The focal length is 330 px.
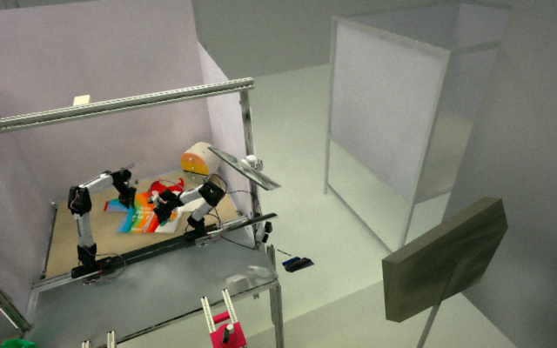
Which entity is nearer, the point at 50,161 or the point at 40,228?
the point at 40,228

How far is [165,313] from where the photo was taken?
1.587 meters

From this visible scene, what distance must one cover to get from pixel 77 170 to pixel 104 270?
2.823 ft

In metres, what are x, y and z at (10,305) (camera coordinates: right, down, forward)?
(-1.167, 0.575, 1.448)

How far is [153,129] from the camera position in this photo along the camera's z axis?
237.5 cm

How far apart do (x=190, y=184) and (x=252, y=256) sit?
2.859 feet

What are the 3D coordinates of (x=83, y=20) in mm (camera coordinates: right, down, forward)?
(-1109, -872, 1884)

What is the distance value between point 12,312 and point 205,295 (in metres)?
0.829

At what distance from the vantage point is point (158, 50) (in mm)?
2126

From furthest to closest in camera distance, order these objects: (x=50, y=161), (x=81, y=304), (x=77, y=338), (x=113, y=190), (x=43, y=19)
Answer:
(x=113, y=190) → (x=50, y=161) → (x=43, y=19) → (x=81, y=304) → (x=77, y=338)

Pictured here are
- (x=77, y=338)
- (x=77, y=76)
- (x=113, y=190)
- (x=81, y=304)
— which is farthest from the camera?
(x=113, y=190)

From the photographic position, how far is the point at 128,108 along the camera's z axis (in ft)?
3.971

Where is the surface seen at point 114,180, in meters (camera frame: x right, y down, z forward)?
(-0.918, 0.037, 1.858)

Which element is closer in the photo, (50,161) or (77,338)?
(77,338)

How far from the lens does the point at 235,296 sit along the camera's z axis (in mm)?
1672

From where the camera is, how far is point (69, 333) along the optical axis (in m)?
1.525

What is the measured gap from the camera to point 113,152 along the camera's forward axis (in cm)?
234.5

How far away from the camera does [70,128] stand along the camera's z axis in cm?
214.8

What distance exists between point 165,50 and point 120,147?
75.4cm

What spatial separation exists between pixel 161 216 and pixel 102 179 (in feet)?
1.251

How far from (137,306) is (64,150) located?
1.231 meters

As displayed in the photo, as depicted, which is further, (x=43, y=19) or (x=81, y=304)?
(x=43, y=19)

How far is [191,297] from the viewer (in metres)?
1.651
